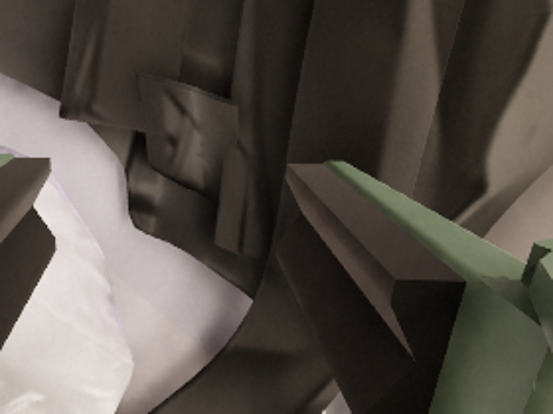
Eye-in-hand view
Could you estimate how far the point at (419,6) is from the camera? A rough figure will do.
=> 5 inches.
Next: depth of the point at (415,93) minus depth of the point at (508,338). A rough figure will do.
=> 3 inches.
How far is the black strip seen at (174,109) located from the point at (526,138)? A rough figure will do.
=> 4 inches.
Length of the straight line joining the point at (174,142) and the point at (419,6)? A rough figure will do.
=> 3 inches.
